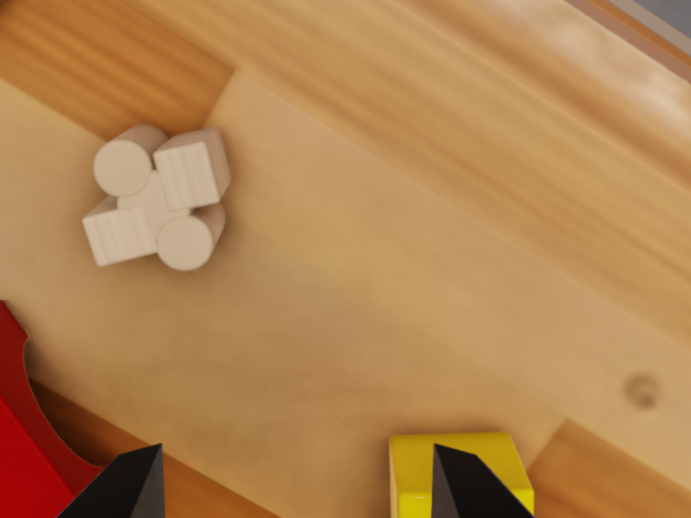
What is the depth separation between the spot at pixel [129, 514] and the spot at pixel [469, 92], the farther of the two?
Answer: Estimated 7.1 centimetres.
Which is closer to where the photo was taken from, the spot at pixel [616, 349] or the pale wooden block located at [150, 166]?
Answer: Should be the pale wooden block located at [150, 166].
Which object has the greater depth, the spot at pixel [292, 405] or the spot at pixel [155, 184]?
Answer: The spot at pixel [292, 405] is the more distant one.
